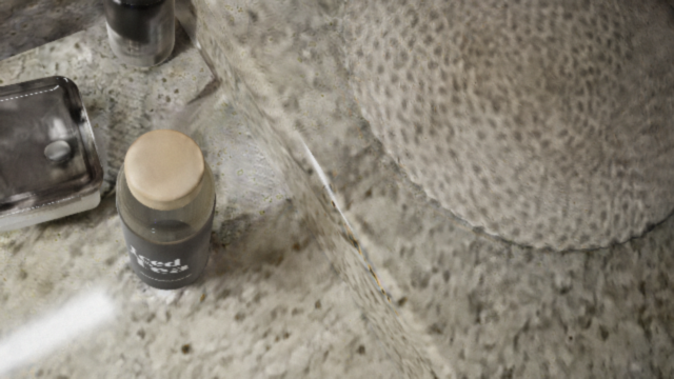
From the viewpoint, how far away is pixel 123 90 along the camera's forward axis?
2.256 ft

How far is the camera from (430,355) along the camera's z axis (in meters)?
0.546

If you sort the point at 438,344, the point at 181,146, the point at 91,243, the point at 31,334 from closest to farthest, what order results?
the point at 181,146
the point at 438,344
the point at 31,334
the point at 91,243

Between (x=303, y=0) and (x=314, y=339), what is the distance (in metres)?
0.321

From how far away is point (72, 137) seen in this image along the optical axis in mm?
584

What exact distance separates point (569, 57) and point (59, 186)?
1.629 feet

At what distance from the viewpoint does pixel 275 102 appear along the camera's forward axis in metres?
0.593

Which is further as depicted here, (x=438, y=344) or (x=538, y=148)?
(x=538, y=148)

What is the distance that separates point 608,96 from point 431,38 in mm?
188

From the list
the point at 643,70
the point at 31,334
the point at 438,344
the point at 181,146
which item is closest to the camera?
the point at 181,146

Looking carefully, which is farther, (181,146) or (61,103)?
(61,103)

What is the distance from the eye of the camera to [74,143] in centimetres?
58.2

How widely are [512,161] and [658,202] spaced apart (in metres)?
0.151

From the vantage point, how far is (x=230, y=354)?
61.8 centimetres

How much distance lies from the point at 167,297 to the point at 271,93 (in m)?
0.212

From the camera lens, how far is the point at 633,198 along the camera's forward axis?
2.080 feet

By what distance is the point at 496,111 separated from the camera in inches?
24.95

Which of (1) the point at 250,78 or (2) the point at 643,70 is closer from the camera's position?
(1) the point at 250,78

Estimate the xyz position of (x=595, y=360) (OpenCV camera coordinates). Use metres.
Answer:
(0.219, 0.145, 0.571)

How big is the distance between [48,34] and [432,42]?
1.251 feet

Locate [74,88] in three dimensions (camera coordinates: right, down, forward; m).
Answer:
(-0.234, -0.090, 0.601)

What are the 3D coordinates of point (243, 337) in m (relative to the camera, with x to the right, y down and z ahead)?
(-0.087, 0.138, 0.627)

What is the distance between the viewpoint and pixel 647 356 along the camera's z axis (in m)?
0.583
